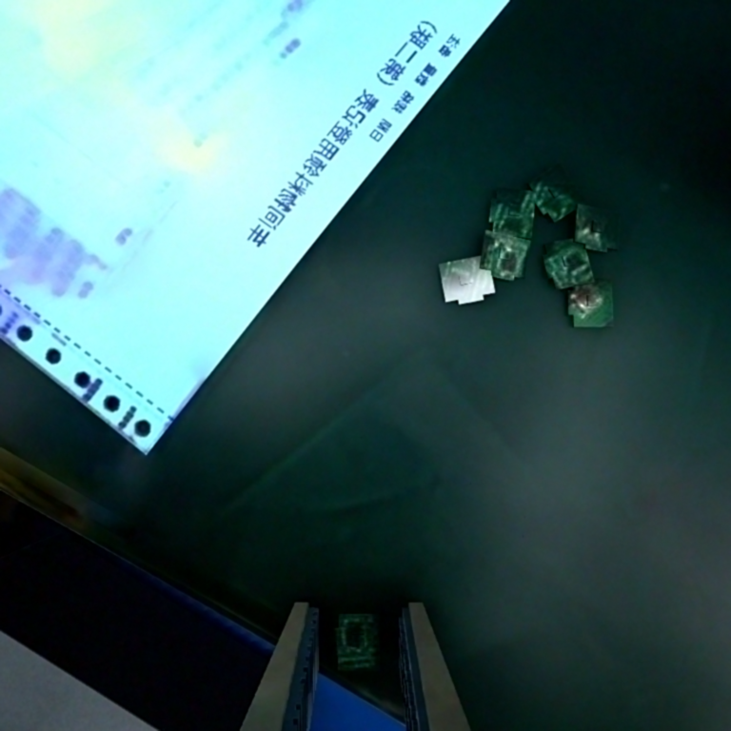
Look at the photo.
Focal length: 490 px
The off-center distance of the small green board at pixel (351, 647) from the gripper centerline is 0.2 cm left.
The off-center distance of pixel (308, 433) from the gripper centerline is 1.6 cm left.
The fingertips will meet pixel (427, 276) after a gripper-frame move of 2.3 cm right, 11.1 cm up and 2.1 cm forward.
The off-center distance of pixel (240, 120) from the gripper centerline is 4.0 cm left.
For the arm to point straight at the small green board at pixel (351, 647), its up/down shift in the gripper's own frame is 0.6 cm down.
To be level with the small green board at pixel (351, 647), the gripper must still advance 0.6 cm.
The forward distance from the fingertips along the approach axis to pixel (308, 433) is 1.6 cm.
